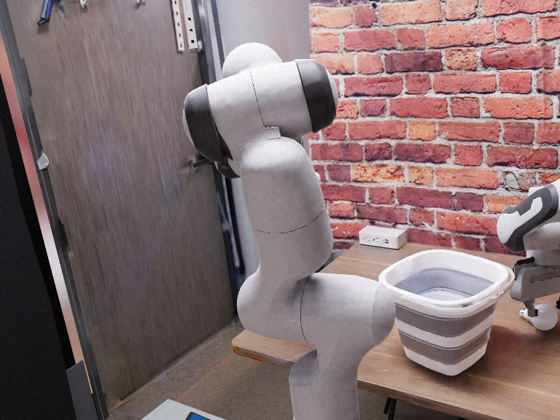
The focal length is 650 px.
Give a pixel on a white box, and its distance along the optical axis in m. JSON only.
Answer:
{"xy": [394, 240], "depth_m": 2.038}

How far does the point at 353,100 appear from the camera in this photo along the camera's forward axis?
203.3 cm

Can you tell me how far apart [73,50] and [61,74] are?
0.360 ft

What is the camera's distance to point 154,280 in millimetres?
3001

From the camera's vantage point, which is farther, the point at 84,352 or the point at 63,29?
the point at 84,352

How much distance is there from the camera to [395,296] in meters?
1.377

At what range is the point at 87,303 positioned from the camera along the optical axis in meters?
2.726

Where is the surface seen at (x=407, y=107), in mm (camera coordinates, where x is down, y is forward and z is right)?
(-309, 1955, 386)

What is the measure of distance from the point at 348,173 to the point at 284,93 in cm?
128.0

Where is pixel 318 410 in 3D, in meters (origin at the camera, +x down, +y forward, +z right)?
(0.316, 1.021, 0.060)

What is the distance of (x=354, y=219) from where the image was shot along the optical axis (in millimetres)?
2185

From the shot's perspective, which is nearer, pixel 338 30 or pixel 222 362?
pixel 338 30

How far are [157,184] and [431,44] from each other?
1.534 meters

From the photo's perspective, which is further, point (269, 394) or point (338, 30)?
point (269, 394)

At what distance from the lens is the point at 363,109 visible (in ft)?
6.643

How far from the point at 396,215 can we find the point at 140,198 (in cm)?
126.9

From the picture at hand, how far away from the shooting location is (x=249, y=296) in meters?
1.007

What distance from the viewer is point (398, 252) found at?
6.651 ft
